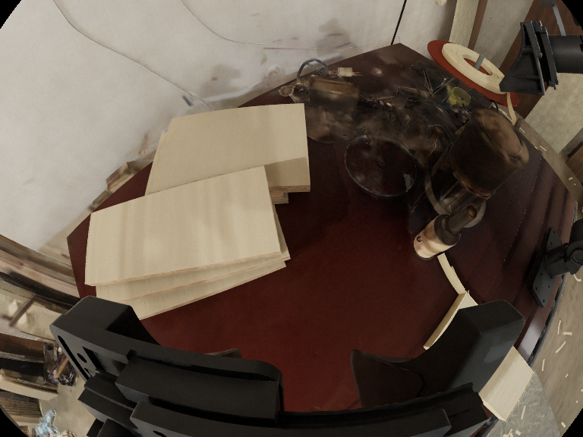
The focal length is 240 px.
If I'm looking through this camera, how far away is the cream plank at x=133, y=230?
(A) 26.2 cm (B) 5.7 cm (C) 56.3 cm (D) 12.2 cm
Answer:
A
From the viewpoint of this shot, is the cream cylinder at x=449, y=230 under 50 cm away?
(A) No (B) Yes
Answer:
B
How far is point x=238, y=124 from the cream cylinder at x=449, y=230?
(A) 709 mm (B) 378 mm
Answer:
B
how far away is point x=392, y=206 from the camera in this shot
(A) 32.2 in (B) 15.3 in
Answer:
B
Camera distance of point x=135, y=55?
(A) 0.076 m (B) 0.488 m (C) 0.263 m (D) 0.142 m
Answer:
B
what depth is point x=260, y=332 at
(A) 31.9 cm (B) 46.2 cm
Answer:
A
